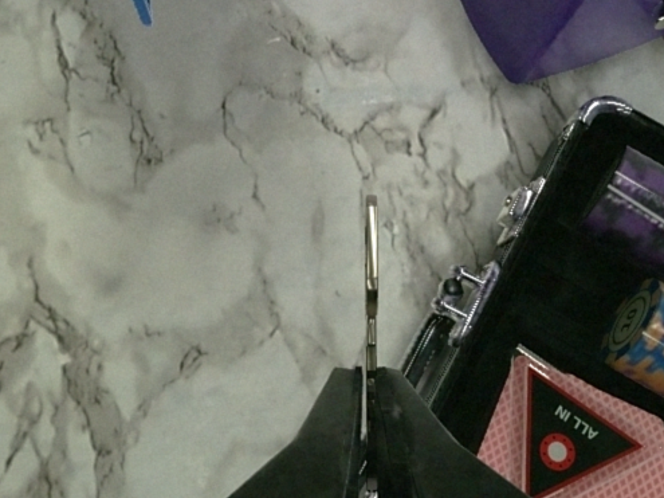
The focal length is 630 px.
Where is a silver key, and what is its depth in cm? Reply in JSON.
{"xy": [369, 216], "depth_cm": 10.7}
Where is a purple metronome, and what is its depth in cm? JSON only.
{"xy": [531, 26], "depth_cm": 26.3}
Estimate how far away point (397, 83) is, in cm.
29.3
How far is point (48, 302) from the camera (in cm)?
26.3
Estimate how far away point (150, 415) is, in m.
0.258
